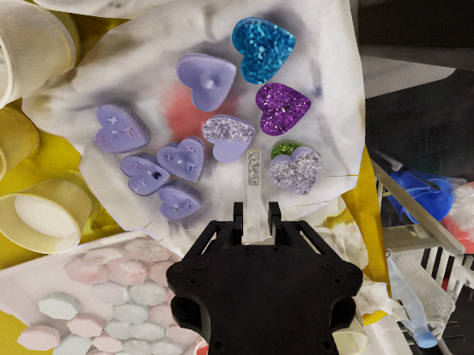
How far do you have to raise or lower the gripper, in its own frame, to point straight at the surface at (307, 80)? up: 9.5 cm
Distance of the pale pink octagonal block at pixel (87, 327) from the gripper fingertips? around 32.7 cm
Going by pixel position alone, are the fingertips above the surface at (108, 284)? yes
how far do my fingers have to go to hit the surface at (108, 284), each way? left: 16.8 cm, down: 13.2 cm, forward: 5.1 cm
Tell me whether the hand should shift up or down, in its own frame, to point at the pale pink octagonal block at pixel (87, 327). down
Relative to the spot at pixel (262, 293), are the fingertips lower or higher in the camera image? higher
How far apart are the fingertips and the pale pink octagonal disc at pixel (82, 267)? around 21.5 cm
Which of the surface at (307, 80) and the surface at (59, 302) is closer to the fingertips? the surface at (307, 80)
